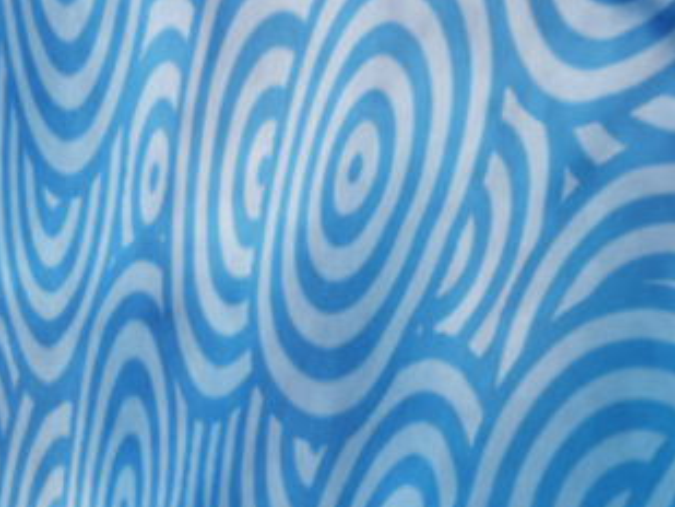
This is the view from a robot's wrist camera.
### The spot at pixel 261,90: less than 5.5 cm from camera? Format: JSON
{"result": false}

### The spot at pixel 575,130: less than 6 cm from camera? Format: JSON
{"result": false}

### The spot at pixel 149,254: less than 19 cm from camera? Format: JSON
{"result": true}

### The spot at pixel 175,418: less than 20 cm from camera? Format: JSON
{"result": true}

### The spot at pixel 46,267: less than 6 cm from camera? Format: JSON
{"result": false}

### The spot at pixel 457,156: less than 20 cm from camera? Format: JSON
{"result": true}

